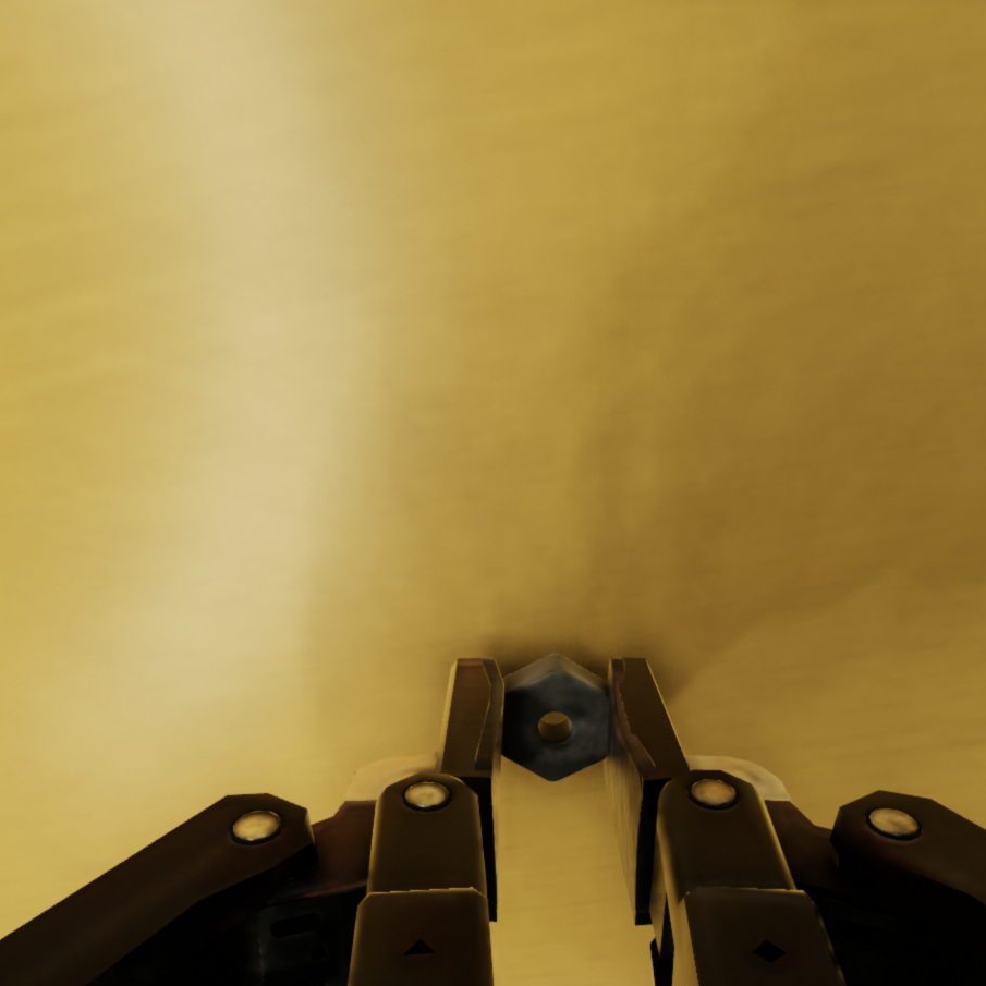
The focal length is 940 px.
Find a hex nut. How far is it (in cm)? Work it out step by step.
Pixel: (567, 696)
Edges: (554, 780), (556, 653)
Span in pixels = √((556 - 554)² + (780 - 653)²) = 127 px
Physical span ≈ 2.1 cm
Distance from the camera = focal length × physical span / span in pixels = 940 × 2.1 / 127 = 15.5 cm
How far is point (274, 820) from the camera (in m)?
0.102
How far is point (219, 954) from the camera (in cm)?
10.9
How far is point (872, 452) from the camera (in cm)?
15.1
